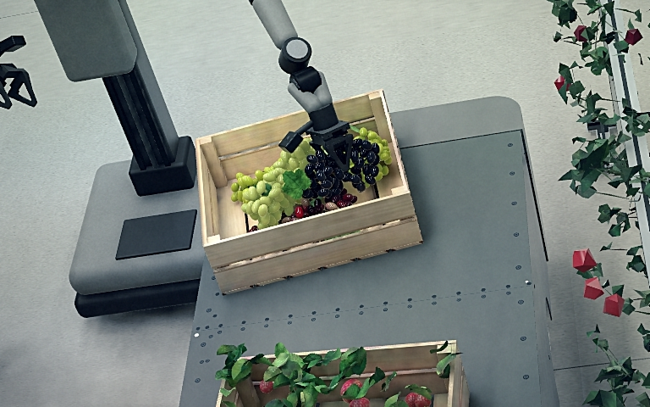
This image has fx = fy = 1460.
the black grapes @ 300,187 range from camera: 3.05 m
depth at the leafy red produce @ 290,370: 2.61 m
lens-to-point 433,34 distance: 4.48 m
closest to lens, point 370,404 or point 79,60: point 370,404
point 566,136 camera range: 3.96 m
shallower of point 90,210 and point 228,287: point 228,287
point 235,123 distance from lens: 4.38 m
